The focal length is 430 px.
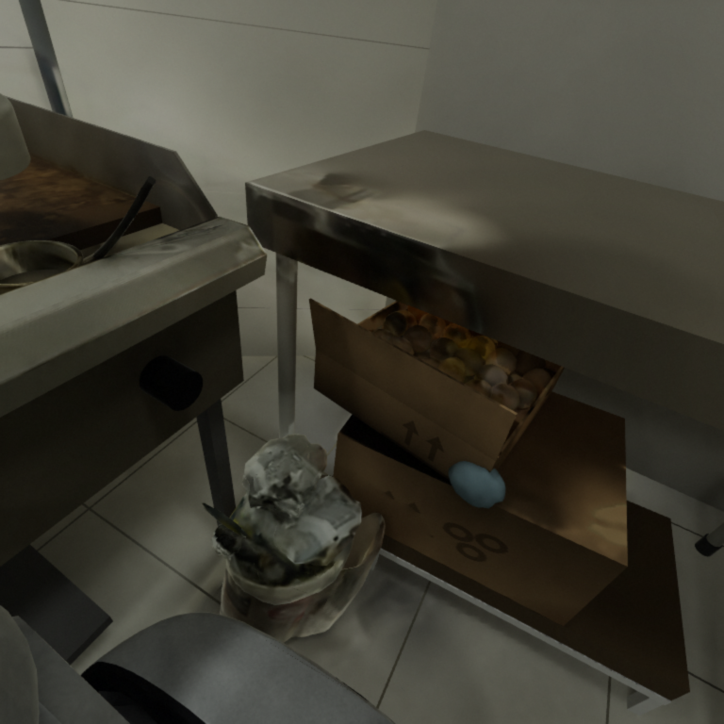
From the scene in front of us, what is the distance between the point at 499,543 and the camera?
83.7cm

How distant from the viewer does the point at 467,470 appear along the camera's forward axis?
0.75m

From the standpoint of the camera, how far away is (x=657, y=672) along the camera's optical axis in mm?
843

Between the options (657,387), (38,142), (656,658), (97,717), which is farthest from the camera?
(656,658)

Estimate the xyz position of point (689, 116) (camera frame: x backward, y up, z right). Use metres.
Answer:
(-0.967, 0.558, 0.744)

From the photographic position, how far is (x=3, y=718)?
0.514 feet

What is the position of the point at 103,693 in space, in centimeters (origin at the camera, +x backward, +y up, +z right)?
(-68.8, -53.6, -41.9)

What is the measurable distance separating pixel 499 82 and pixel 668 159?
1.513ft

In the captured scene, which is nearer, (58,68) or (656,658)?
(656,658)

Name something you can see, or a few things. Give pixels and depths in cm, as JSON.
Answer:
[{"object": "crumpled rubbish wrappers", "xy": [286, 550], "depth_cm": 77.5}, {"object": "brown cardboard", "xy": [539, 512], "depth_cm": 78.4}, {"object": "black handled saucepan", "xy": [15, 254], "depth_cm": 47.4}]

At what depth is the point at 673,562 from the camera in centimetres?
103.1

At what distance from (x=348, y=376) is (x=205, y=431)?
300 millimetres

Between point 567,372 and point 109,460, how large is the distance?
1348 mm

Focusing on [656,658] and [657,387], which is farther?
[656,658]

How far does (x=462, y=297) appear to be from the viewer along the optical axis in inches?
22.15

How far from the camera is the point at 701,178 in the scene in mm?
1010

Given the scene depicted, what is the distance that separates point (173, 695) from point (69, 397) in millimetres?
461

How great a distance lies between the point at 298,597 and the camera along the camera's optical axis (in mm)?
798
